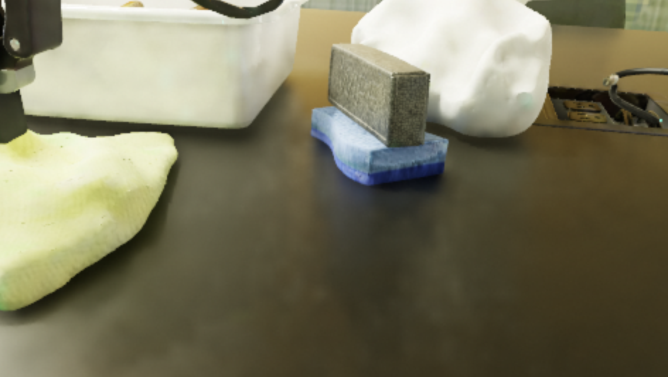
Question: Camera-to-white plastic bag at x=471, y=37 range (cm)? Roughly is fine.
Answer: 49 centimeters

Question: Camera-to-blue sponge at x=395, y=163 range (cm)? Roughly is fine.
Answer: 39 centimeters

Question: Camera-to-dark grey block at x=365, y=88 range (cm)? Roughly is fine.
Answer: 40 centimeters

